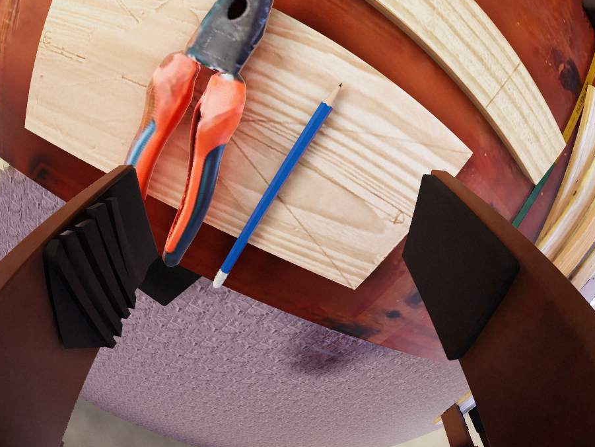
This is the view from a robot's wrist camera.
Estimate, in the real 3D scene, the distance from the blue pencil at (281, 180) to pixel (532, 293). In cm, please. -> The distance from the blue pencil at (281, 180) to pixel (532, 293) is 14.8 centimeters.
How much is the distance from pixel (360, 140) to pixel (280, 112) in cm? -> The direct distance between pixel (360, 140) and pixel (280, 112) works out to 5.0 centimeters.
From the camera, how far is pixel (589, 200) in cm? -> Seen from the camera, pixel (589, 200) lies at a depth of 19.0 centimeters.
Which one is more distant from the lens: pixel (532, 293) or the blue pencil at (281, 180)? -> Of pixel (532, 293) and the blue pencil at (281, 180), the one with the larger depth is the blue pencil at (281, 180).
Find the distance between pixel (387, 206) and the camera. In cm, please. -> The range from the camera to pixel (387, 206) is 18.6 centimeters.
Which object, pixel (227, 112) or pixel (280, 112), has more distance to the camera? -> In this photo, of pixel (227, 112) and pixel (280, 112), the more distant one is pixel (280, 112).
